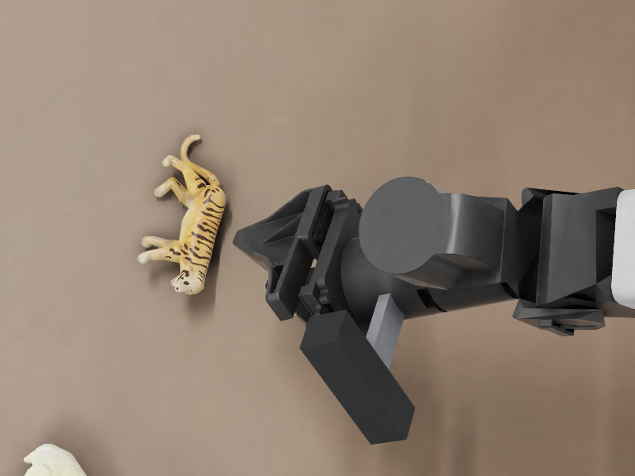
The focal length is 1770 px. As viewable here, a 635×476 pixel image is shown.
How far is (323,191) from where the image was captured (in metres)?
1.132

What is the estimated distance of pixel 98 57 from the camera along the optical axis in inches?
51.73

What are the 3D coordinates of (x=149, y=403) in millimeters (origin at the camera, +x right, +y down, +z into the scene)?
(-120, 119, 1265)

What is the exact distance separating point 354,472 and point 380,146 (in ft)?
0.788

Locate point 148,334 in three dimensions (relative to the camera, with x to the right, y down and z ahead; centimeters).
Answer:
(-12.2, 6.9, 127.4)

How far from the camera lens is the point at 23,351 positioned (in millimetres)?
1269

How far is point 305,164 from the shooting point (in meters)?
1.303

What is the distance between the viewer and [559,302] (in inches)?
40.11

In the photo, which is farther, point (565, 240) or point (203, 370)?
point (203, 370)

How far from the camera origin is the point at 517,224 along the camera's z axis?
1033mm

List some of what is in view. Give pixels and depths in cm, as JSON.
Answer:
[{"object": "yellow tiger toy", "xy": [198, 230], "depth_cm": 126.3}]

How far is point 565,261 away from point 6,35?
19.91 inches

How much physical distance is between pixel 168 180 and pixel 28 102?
0.122 m

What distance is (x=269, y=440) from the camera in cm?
126.2

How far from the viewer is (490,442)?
126.6 centimetres

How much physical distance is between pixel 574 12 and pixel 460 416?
12.49 inches
